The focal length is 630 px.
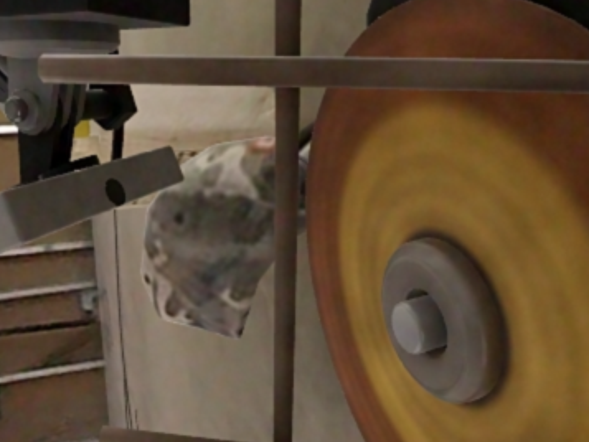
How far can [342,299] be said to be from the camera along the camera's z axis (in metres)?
0.151

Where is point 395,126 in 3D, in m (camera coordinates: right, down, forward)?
(0.018, -0.017, 0.117)

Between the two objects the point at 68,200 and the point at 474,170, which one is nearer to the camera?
the point at 474,170

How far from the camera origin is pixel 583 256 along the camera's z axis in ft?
0.278

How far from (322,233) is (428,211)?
0.044 metres

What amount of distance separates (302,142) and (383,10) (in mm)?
367

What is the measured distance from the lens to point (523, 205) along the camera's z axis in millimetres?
92

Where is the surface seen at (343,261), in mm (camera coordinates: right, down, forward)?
(11, 9, 146)

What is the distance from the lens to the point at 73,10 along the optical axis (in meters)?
0.141

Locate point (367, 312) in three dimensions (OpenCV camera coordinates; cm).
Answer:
(1.5, 2.0, 14.1)

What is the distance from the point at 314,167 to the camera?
15.1 cm

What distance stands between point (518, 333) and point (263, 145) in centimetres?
40.7

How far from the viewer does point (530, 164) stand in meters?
0.089

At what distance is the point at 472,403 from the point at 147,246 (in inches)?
16.05

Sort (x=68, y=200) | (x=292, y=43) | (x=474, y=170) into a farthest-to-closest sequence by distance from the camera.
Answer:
(x=68, y=200)
(x=474, y=170)
(x=292, y=43)

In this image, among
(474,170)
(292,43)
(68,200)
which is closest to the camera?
(292,43)

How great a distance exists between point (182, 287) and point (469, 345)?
39.0 cm

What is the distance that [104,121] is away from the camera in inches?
8.14

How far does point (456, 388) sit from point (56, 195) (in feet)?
0.346

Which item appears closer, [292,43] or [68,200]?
[292,43]

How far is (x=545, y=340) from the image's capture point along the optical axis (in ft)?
0.308

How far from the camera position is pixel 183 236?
0.467 meters
